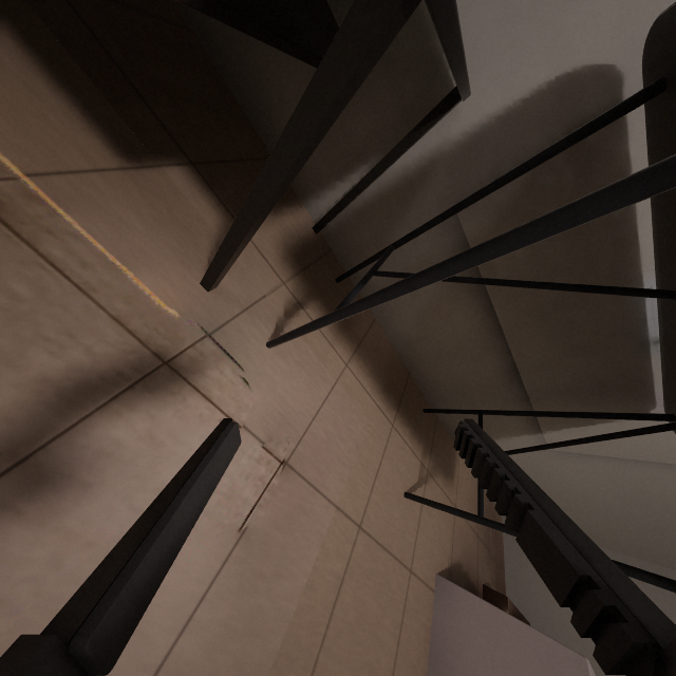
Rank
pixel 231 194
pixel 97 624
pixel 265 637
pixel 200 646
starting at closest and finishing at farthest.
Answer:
1. pixel 97 624
2. pixel 200 646
3. pixel 265 637
4. pixel 231 194

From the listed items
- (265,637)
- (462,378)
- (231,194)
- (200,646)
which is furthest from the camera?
(462,378)

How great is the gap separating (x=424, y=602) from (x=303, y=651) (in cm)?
68.8

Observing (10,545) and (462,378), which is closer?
(10,545)

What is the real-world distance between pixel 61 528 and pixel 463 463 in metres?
1.93

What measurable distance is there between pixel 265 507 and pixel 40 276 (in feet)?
2.28

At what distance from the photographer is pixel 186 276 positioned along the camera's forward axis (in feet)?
1.76

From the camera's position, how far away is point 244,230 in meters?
0.37

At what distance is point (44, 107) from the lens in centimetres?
42.4

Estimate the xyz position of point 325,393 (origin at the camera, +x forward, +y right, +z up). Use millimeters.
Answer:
(771, -46, -211)

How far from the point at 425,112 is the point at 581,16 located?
29.9 cm

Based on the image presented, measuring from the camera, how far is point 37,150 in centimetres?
40.4

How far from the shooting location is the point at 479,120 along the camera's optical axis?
1.812ft

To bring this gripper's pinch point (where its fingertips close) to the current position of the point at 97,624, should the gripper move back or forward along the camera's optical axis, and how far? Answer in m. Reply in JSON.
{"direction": "back", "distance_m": 0.051}

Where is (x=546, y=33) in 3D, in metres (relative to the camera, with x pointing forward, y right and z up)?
(0.440, 0.452, 0.660)

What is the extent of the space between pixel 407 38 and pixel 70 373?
42.69 inches

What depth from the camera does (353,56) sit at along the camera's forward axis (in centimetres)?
18.2

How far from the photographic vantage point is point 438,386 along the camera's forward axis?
122.6cm

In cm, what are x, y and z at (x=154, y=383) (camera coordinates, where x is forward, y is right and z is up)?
(45.0, -40.6, -10.2)

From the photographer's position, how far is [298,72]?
656 mm

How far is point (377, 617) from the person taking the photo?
2.358 ft

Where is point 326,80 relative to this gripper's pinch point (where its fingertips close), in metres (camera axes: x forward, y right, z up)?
(0.112, -0.015, 0.293)

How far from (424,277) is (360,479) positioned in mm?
820

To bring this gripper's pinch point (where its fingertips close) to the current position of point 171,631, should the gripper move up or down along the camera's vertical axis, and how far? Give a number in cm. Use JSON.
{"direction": "down", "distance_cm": 52.6}

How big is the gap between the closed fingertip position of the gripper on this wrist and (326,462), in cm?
73.9

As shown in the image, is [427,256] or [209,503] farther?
[427,256]

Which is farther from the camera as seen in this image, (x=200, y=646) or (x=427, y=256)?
(x=427, y=256)
